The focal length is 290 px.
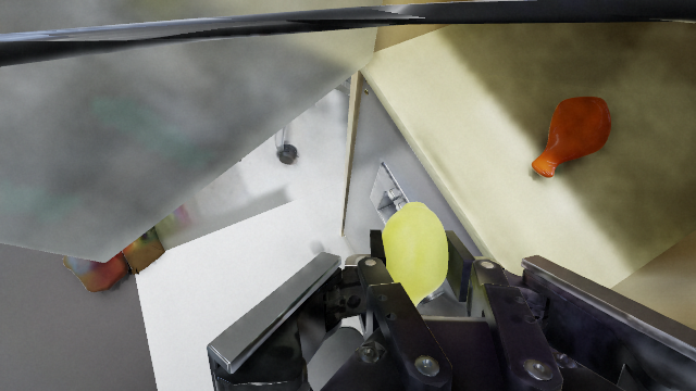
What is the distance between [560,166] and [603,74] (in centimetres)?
11.9

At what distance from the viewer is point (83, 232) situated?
15.5cm

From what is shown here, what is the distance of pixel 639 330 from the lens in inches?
3.27

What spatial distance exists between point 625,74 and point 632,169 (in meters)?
0.105

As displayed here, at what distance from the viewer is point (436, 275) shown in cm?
14.5

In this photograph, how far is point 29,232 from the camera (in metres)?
0.133

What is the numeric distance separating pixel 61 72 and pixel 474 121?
252mm

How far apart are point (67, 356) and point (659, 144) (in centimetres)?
127.4

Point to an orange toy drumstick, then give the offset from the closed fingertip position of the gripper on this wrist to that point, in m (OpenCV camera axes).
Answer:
[587, 128], offset (0.143, -0.077, 0.047)

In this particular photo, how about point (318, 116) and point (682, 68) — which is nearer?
point (682, 68)

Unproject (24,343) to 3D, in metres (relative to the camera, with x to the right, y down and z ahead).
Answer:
(-0.901, 0.413, 0.806)

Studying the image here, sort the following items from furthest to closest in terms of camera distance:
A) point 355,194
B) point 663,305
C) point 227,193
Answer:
1. point 227,193
2. point 355,194
3. point 663,305

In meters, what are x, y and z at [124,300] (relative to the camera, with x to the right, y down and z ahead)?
(-0.663, 0.311, 0.858)

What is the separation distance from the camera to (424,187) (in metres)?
0.268

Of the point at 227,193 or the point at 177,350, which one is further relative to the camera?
the point at 227,193

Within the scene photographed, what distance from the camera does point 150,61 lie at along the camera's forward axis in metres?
0.119

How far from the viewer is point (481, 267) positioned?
0.118 meters

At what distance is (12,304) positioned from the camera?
2.753 feet
